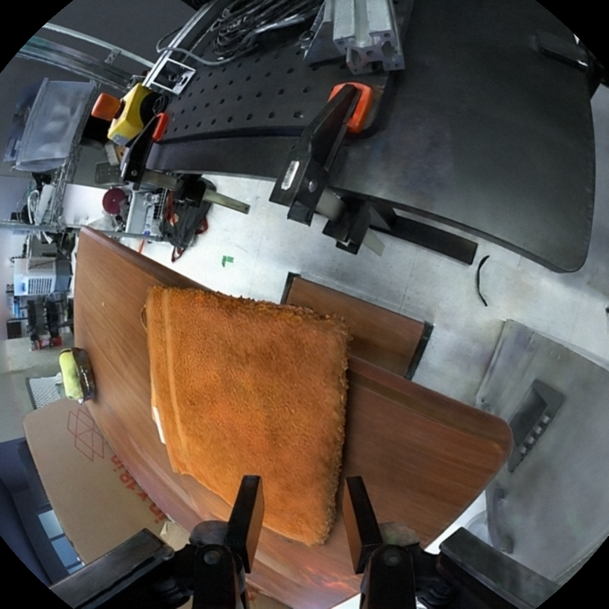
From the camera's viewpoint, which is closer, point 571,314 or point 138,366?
point 138,366

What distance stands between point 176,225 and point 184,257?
206 mm

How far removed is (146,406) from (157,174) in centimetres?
28.7

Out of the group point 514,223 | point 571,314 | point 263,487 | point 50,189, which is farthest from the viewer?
point 50,189

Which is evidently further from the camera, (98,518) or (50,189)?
(50,189)

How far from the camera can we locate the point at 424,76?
0.126 metres

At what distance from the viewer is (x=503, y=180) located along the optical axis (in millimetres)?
115

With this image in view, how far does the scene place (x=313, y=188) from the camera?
140mm

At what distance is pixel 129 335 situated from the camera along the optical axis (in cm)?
23.2

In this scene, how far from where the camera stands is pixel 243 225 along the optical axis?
3.588ft

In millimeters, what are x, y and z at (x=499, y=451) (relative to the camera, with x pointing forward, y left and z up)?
(90, -95, -71)

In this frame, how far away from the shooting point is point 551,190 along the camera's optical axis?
9.9 cm

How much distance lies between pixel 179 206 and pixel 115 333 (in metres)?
1.081

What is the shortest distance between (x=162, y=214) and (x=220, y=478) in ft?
4.542

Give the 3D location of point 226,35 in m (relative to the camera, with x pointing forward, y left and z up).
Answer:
(0.168, 0.084, 0.290)

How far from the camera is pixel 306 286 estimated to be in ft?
3.004

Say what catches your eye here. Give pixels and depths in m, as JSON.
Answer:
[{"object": "metal bowl", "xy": [89, 383], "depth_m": 0.308}, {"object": "orange folded towel", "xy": [263, 382], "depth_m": 0.141}]

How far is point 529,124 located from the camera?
0.320ft
